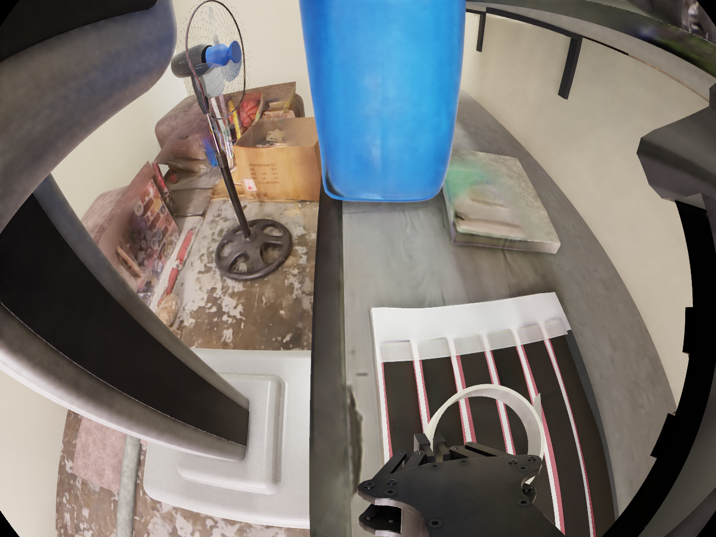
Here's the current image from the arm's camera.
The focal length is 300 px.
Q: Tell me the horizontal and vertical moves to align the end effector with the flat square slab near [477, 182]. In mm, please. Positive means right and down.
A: +134, -275
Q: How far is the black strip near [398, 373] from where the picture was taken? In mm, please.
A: 244
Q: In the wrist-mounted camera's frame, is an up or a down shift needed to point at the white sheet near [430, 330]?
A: up
